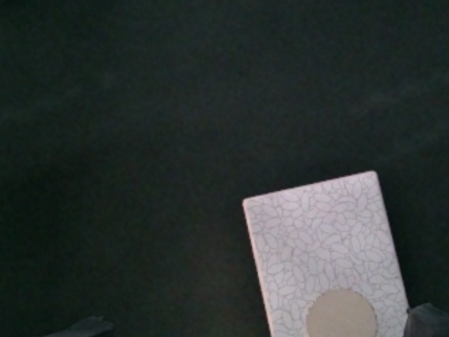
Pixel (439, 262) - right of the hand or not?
yes
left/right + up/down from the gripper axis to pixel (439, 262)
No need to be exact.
right: 0.05 m / down: 0.03 m
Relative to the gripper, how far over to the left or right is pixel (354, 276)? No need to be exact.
right: 0.02 m
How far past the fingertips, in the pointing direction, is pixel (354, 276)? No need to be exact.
about 0.04 m
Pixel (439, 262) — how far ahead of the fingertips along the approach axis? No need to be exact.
about 0.06 m
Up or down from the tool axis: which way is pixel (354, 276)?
down
